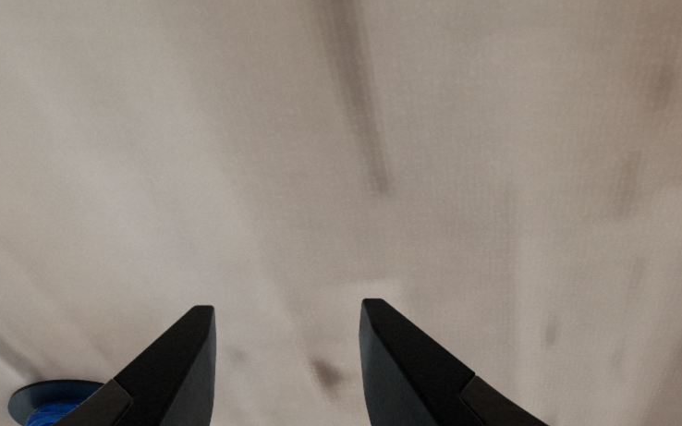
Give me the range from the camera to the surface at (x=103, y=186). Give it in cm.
22.0 centimeters.
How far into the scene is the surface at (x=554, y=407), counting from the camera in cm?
35.4 centimeters.
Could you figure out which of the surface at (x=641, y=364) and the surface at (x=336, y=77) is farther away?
The surface at (x=641, y=364).
